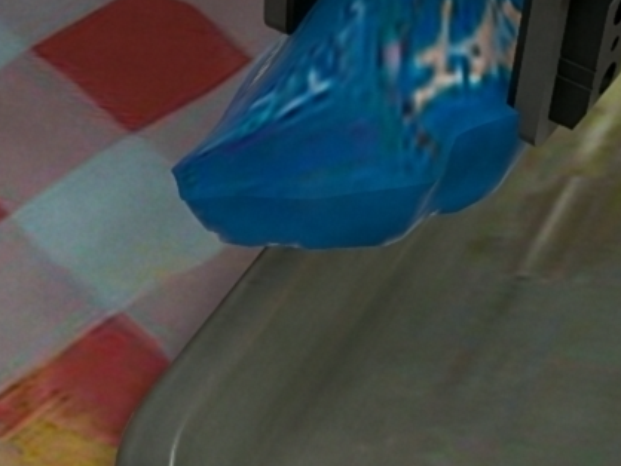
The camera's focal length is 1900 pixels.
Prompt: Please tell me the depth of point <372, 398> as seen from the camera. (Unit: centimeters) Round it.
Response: It's about 42 centimeters away.

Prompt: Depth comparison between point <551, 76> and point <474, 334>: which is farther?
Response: Point <474, 334> is further away.

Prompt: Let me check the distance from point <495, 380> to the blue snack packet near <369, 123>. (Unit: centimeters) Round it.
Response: Somewhere around 11 centimeters.

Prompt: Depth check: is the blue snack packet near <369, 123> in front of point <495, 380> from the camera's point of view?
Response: yes

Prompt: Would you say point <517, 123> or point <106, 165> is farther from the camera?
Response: Point <106, 165>, it's more distant.

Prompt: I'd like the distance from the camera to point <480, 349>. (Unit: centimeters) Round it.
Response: It's roughly 43 centimeters from the lens.

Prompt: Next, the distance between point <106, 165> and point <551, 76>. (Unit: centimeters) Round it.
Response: Estimated: 17 centimeters.

